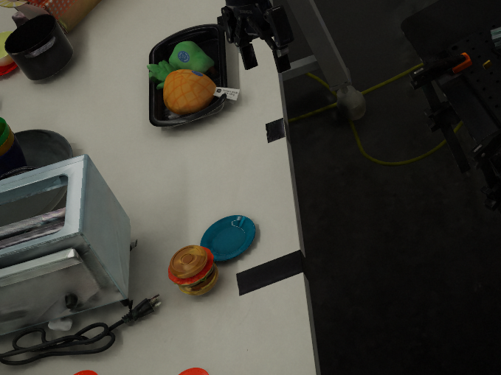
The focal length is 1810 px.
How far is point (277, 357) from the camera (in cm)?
277.0
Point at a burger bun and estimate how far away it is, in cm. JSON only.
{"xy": [189, 267], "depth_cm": 288.4}
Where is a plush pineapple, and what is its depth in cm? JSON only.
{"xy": [194, 98], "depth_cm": 319.6}
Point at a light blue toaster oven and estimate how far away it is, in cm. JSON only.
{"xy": [48, 278], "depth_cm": 289.7}
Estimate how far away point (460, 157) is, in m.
3.145
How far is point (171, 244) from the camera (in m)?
3.036
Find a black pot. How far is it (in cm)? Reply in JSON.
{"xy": [36, 54], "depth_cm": 341.4}
